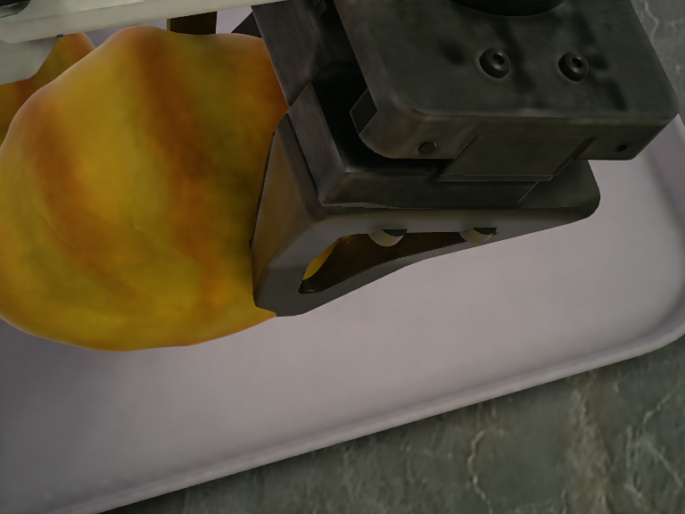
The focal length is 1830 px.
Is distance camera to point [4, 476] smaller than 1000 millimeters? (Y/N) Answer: Y.
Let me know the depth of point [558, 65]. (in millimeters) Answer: Somewhere near 328 millimeters.
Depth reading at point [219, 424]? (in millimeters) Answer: 486 millimeters.
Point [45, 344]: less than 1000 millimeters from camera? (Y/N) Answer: Y.
